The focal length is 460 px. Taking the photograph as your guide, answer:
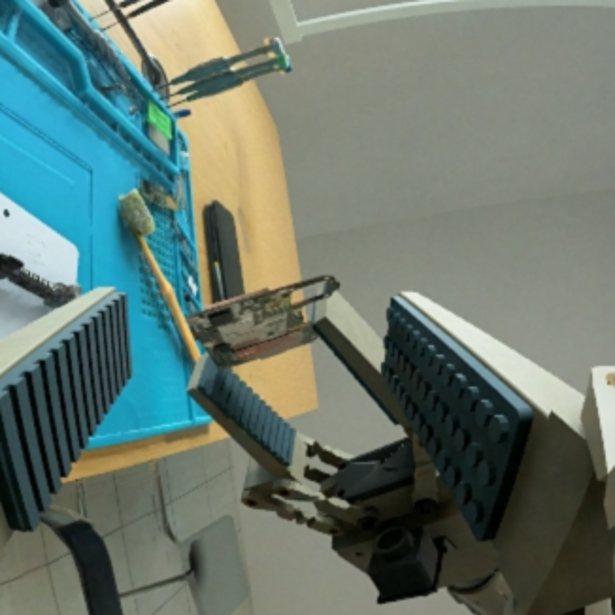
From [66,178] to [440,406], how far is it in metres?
0.26

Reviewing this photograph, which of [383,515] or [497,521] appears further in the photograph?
[383,515]

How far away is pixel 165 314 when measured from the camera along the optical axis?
357 mm

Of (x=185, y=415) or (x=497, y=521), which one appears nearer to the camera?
(x=497, y=521)

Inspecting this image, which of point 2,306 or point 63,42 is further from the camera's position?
point 63,42

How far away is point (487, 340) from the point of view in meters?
0.07

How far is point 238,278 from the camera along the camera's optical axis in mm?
544

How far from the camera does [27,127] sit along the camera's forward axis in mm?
209

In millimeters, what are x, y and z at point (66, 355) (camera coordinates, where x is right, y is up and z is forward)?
(-35, -7, 61)

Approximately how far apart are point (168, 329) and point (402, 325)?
302 mm

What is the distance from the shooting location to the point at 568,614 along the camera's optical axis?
39 mm

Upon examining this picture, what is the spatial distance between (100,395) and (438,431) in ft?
0.19

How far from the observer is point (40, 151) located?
22.0cm

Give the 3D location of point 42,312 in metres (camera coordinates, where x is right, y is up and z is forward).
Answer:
(-0.131, -0.002, 0.201)

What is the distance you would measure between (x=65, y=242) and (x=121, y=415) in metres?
0.11

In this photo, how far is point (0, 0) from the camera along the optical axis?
18.0cm

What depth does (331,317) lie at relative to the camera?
13.9 centimetres
